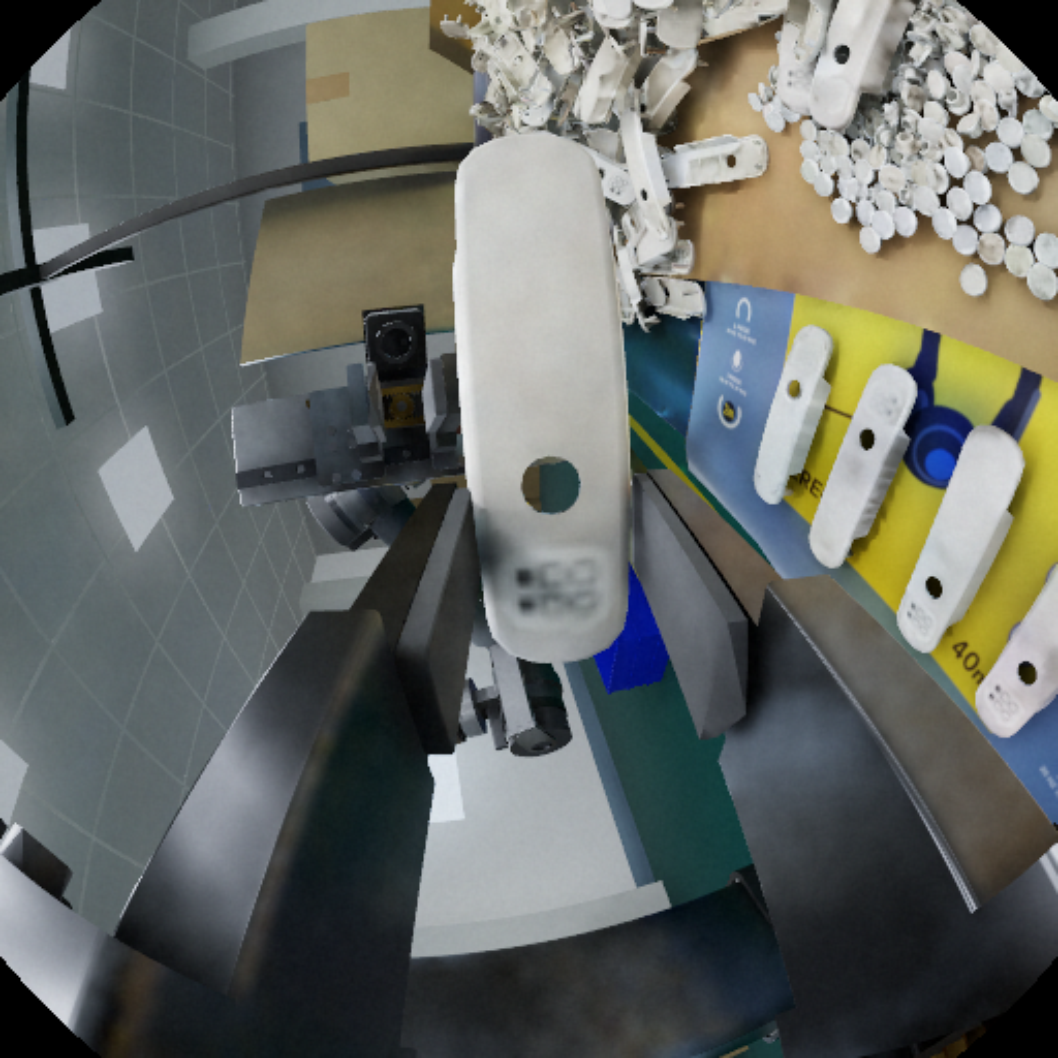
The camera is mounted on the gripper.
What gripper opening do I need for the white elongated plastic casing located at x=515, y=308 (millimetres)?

25

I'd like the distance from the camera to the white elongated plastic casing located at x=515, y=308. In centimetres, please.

6.3

